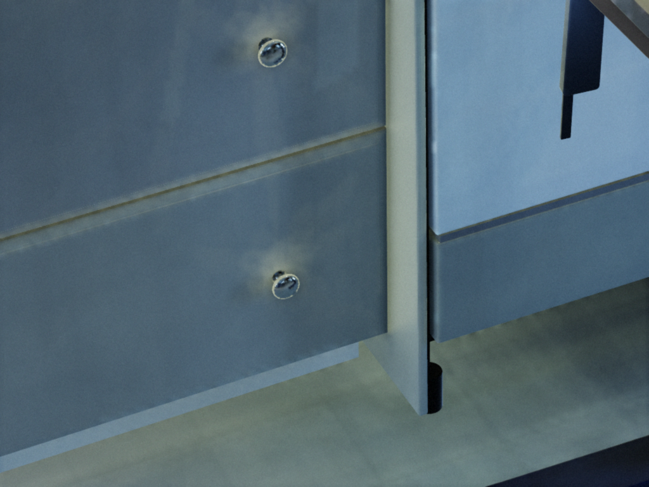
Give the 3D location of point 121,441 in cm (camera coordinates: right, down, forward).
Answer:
(-23.2, 22.7, 289.3)

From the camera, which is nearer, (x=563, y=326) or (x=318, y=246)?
(x=318, y=246)

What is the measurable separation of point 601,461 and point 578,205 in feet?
0.927

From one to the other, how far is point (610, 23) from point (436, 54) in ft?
0.662

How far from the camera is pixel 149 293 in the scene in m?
2.673

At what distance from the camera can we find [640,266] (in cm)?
285.3

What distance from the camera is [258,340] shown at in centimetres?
278.2

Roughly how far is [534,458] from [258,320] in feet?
1.179

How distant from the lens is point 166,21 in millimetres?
2476

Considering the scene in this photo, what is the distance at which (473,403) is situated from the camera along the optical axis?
2.931 metres

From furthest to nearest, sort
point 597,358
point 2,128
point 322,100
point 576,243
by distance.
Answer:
point 597,358
point 576,243
point 322,100
point 2,128

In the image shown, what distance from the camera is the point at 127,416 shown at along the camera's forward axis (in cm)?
289.1

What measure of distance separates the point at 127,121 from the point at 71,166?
7.2cm

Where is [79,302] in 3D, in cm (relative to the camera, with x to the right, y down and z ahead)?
(-25.6, 6.1, 263.8)

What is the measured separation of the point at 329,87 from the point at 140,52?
0.230 meters

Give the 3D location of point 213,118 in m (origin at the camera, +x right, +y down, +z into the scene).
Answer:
(-0.113, -0.127, 2.573)

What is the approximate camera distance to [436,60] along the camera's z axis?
2568 mm

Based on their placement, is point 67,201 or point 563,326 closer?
point 67,201

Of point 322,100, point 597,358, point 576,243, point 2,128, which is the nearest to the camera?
point 2,128

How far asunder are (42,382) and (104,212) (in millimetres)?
214

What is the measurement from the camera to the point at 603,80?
267.7 cm

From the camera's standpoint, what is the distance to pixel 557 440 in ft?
9.446
